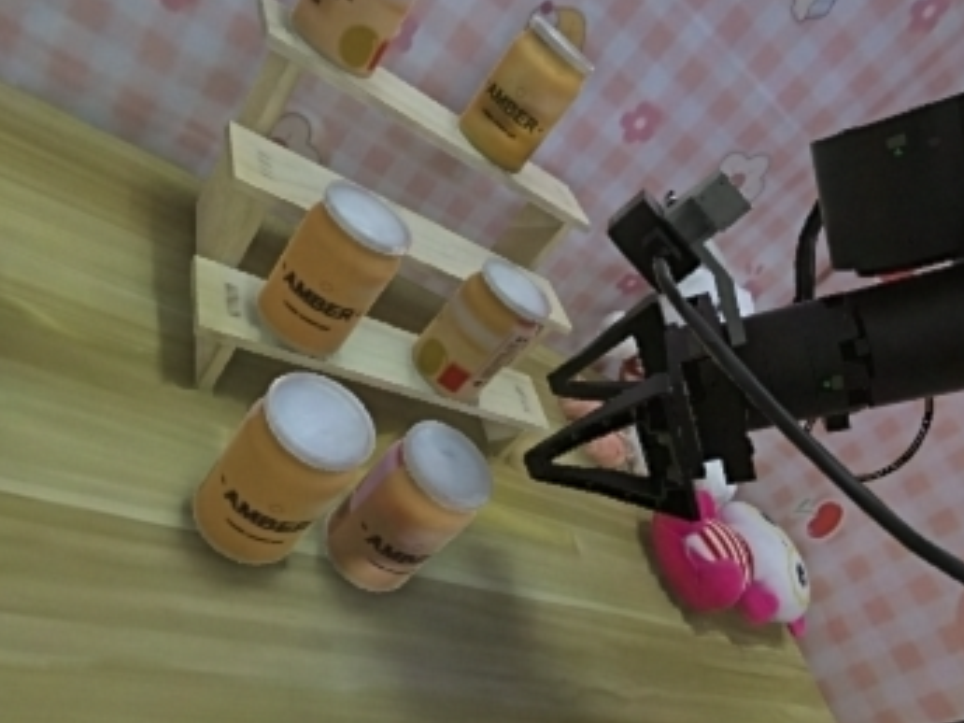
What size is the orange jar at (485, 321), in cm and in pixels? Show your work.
Real span ≈ 11.0 cm
Edges: (428, 383), (529, 275)
Apparent span = √((529 − 428)² + (383 − 275)²) = 148 px
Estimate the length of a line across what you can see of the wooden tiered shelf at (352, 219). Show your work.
Real span ≈ 28.4 cm
Edges: (207, 184), (540, 264)
Apparent span = √((540 − 207)² + (264 − 184)²) = 342 px
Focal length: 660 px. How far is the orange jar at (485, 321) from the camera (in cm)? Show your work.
Distance from the camera = focal length × real span ÷ apparent span = 660 × 11.0 ÷ 148 = 49.1 cm
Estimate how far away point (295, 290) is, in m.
0.40
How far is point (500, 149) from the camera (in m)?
0.51
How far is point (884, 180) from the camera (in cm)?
26.8
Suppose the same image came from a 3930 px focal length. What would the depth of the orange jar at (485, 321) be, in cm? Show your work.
Distance from the camera = focal length × real span ÷ apparent span = 3930 × 11.0 ÷ 148 = 292.1 cm
